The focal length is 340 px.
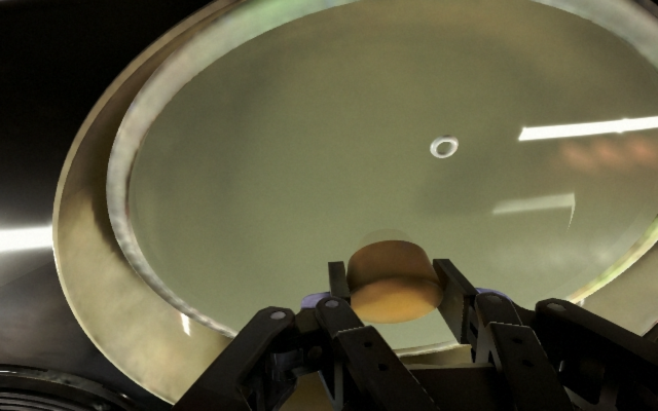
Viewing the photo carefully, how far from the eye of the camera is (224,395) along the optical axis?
3.13 inches

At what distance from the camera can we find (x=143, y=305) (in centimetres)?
19.6

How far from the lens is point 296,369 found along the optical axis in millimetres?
112

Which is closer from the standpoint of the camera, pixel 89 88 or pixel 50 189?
pixel 89 88

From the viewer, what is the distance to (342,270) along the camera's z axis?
0.496ft

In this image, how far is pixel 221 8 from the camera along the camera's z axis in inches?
3.45

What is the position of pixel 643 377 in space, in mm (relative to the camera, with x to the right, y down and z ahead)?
(82, 45, 89)

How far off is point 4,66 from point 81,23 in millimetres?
44

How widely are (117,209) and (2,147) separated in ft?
0.326

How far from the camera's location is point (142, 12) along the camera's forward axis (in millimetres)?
143

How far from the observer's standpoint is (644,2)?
9.1 cm

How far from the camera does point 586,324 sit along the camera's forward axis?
0.344ft

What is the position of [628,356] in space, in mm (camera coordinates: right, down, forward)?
(81, 41, 92)

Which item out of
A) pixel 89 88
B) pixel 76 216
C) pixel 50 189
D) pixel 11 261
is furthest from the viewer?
pixel 11 261

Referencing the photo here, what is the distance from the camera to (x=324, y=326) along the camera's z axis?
109 millimetres

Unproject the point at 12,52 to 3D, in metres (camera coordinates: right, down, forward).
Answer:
(-0.138, -0.067, 0.149)

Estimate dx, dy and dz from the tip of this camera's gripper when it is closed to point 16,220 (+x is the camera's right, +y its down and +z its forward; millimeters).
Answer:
(-212, -27, 33)

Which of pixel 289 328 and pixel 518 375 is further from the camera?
pixel 289 328

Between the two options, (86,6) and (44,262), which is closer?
(86,6)

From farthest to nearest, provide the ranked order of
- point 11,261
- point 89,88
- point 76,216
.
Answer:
1. point 11,261
2. point 89,88
3. point 76,216

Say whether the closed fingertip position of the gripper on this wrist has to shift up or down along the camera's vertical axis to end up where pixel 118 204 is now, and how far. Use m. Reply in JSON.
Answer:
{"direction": "up", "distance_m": 0.036}

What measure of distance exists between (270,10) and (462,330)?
0.125m

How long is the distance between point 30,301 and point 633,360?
1.080ft

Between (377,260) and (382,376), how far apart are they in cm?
6.8

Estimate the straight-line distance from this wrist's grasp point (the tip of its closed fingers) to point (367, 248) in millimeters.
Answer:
24

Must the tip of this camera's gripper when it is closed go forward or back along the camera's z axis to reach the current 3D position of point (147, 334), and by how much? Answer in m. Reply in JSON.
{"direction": "forward", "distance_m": 0.031}

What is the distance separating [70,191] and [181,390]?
148mm
